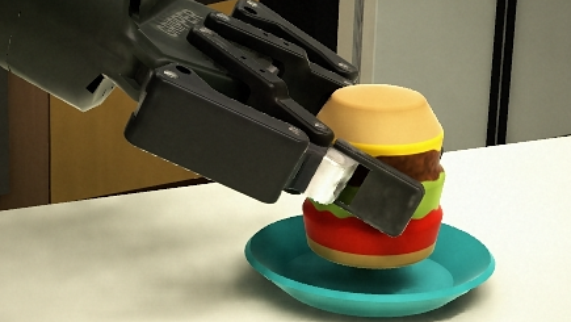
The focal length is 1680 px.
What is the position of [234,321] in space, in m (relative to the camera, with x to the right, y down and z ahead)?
(-0.019, 0.058, 0.607)

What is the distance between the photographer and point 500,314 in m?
0.622

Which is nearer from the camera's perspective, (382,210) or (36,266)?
(382,210)

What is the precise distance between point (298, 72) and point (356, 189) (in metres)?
0.062

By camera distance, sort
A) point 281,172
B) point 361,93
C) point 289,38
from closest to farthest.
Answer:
point 281,172
point 361,93
point 289,38

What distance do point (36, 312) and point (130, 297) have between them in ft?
0.121

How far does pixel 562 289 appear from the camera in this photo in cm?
64.8

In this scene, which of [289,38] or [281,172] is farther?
[289,38]

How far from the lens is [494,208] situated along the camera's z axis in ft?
2.424

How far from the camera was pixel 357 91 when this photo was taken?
622mm

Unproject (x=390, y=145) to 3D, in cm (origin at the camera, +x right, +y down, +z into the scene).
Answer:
(3.8, -0.6, 60.4)

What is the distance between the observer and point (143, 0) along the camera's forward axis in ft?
2.010

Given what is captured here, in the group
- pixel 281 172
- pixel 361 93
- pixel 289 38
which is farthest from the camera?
pixel 289 38

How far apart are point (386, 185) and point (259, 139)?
0.180 ft

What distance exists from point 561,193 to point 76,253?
23.0cm

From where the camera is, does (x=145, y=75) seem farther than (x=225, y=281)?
No

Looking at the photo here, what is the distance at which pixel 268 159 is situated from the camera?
578 mm

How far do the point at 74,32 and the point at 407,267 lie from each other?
0.529 ft

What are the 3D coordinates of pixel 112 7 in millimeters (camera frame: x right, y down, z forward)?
(-62, -55, 600)

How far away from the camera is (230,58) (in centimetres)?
60.7

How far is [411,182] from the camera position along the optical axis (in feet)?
1.972

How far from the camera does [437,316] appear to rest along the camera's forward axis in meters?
0.619
